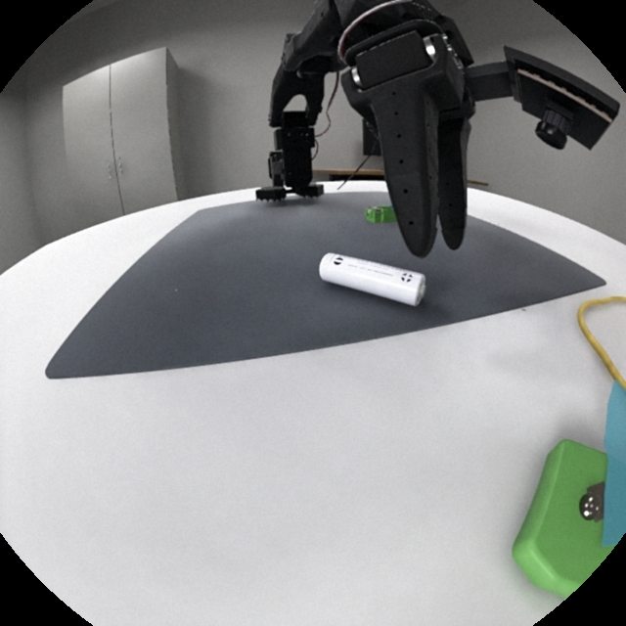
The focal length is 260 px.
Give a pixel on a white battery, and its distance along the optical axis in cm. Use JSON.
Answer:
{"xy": [401, 281], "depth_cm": 10.5}

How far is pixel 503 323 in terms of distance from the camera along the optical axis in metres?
0.098

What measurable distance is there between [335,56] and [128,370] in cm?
29.6

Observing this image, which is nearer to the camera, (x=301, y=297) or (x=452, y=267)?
(x=301, y=297)

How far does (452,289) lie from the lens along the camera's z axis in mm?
124

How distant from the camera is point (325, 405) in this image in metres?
0.071

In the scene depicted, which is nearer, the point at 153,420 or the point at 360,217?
the point at 153,420

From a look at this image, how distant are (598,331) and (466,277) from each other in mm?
91

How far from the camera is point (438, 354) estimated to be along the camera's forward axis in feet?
0.281

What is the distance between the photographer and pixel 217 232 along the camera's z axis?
251 millimetres

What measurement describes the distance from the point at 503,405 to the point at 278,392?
2.76 inches

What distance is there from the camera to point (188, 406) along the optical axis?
2.78 inches

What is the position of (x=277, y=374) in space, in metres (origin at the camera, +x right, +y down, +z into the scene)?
(-0.011, 0.020, 0.082)

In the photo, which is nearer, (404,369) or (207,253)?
(404,369)

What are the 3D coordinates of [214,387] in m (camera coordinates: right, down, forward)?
(-0.031, 0.024, 0.077)

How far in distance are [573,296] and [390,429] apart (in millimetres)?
171

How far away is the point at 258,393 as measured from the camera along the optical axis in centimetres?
7.5

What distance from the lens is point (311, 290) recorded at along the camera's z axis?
128 millimetres

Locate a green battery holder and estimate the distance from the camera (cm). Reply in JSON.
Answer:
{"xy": [388, 216], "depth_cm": 24.8}
